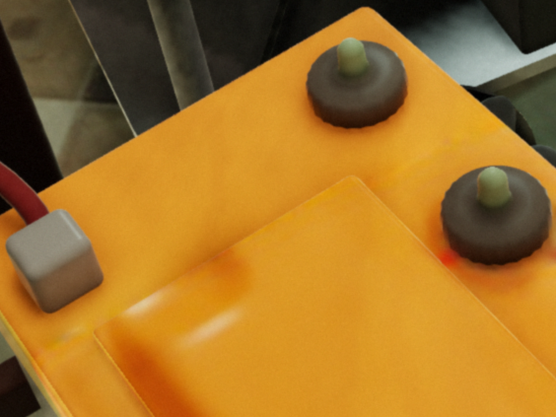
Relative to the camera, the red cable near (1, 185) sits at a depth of 53.2 cm.
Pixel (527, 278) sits 50.3 cm from the camera.
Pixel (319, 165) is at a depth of 54.9 cm.
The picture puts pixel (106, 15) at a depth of 95.6 cm.
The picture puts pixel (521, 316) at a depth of 49.4 cm.
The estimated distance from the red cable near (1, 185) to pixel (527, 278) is 17.4 cm.
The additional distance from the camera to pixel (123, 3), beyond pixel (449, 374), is 48.0 cm.
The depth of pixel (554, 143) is 104.3 cm.
